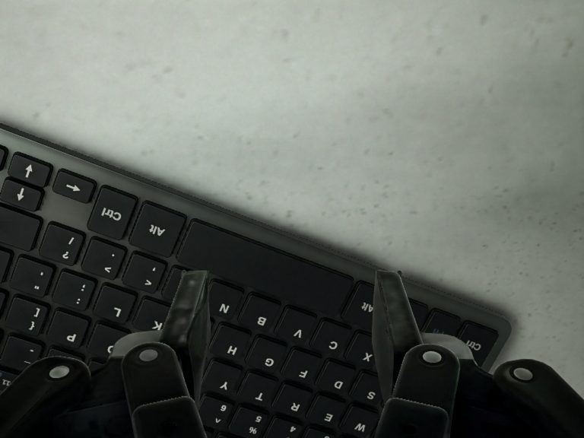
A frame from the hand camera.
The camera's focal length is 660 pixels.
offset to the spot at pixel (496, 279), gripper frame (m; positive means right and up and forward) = 0.10, -0.06, 0.12
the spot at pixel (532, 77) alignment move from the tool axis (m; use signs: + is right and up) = 0.10, 0.04
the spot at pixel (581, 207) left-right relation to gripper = right
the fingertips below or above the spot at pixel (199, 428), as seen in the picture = above
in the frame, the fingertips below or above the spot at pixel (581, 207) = below
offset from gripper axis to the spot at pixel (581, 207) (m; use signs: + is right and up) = 0.14, -0.02
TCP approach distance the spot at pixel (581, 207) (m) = 0.12
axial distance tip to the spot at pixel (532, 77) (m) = 0.11
